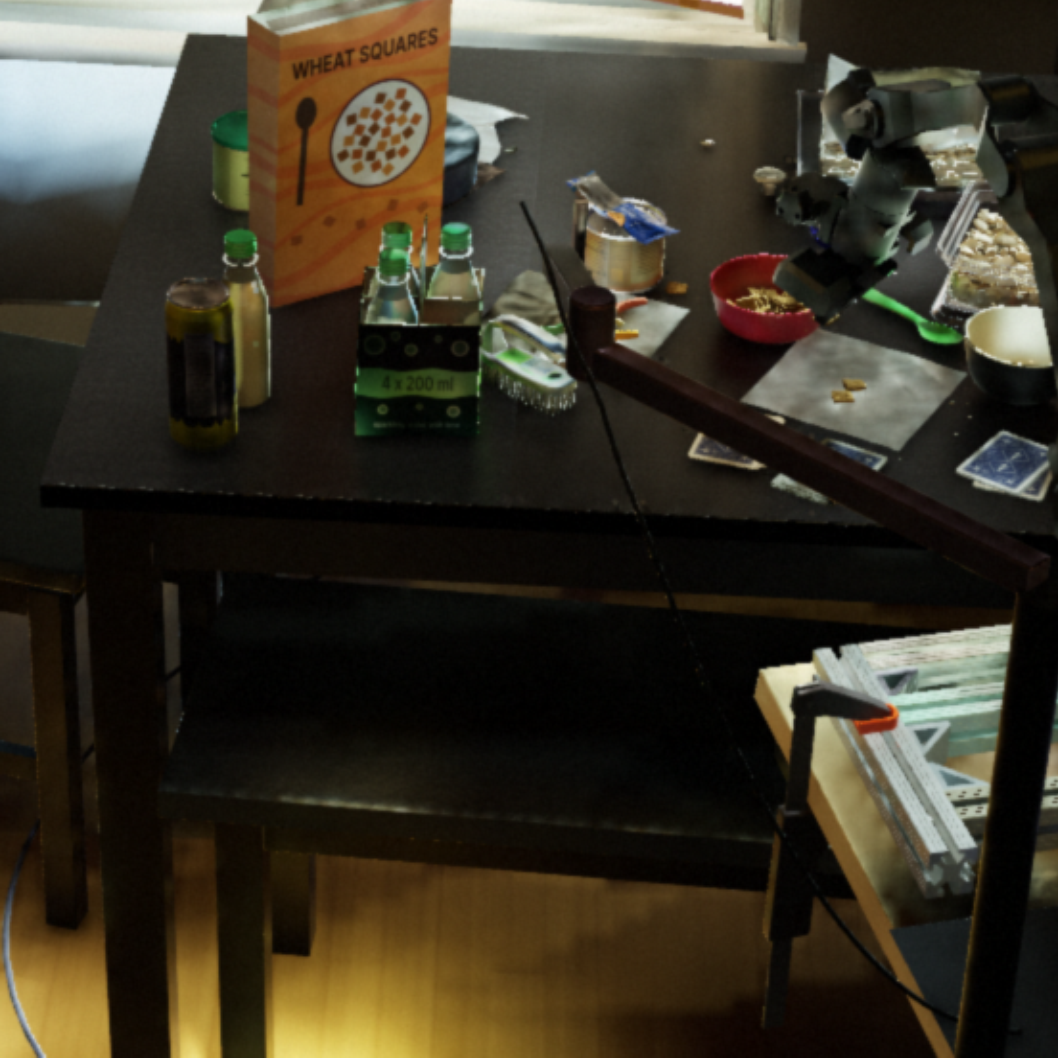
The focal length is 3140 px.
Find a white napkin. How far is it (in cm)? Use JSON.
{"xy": [832, 359], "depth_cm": 298.1}
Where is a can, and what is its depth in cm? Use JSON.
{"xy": [194, 388], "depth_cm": 275.4}
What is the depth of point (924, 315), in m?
3.067
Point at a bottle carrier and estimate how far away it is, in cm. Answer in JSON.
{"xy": [434, 380], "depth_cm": 280.3}
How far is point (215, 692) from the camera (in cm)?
299.8
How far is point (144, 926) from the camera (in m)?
3.020
